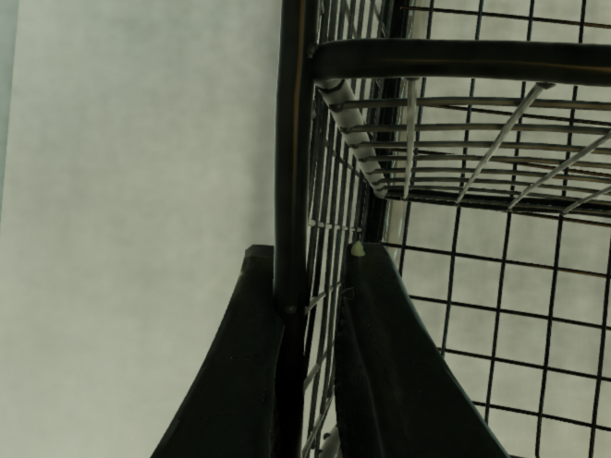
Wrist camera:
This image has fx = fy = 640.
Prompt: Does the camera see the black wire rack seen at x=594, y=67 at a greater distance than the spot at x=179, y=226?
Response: no

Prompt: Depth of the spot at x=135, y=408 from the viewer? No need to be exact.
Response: The depth of the spot at x=135, y=408 is 23 cm.

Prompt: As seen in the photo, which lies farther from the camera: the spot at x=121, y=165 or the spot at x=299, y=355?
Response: Out of the spot at x=121, y=165 and the spot at x=299, y=355, the one further from the camera is the spot at x=121, y=165.

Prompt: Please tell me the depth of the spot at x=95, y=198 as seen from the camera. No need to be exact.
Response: From the viewpoint of this photo, the spot at x=95, y=198 is 23 cm away.

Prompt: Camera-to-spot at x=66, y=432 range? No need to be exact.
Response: The z-distance from the camera to the spot at x=66, y=432 is 23 cm.

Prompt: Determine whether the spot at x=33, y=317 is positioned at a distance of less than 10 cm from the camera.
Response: no

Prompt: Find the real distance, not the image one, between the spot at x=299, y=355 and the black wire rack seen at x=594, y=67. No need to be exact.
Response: The distance from the spot at x=299, y=355 to the black wire rack seen at x=594, y=67 is 5 cm.

